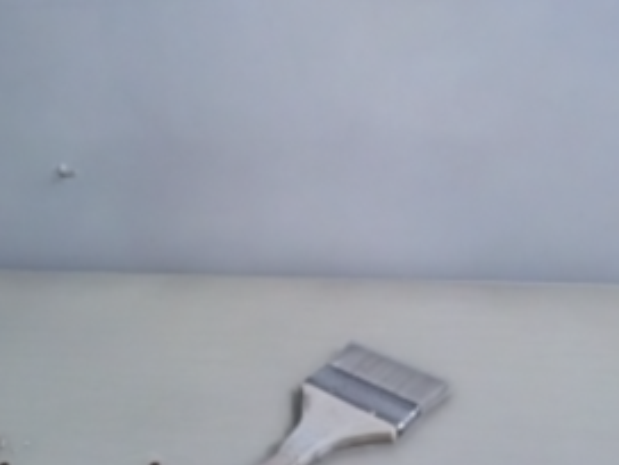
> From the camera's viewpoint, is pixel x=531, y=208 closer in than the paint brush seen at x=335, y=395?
no
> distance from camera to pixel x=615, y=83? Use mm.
536 mm or so.
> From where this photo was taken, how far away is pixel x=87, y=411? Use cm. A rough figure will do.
52 cm from the camera.
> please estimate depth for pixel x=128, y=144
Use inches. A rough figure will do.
Around 27 in.
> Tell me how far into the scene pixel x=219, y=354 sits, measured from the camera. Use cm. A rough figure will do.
Estimated at 57 cm.
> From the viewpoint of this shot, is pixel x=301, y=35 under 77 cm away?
yes
